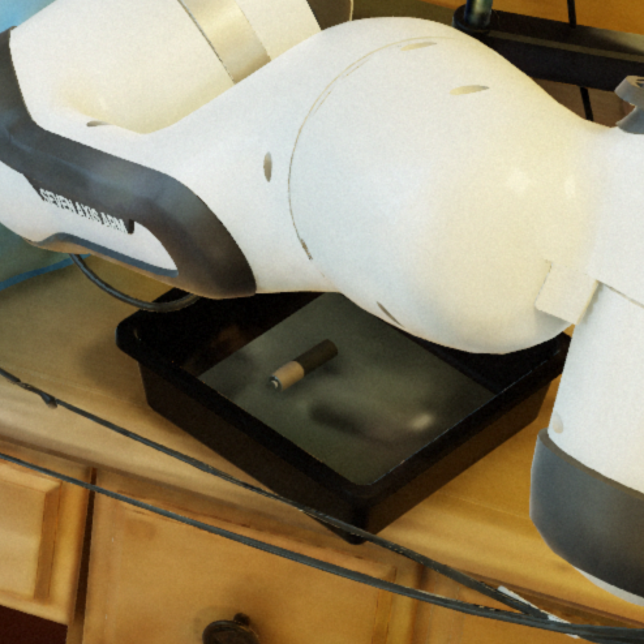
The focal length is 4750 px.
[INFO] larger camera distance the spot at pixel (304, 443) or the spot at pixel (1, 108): The spot at pixel (304, 443)
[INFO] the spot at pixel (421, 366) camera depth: 2.46m
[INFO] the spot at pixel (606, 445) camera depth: 1.72m
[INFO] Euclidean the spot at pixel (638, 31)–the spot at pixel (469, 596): 0.30m
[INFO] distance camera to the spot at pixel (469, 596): 2.41m
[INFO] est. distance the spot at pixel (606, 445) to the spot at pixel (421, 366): 0.74m
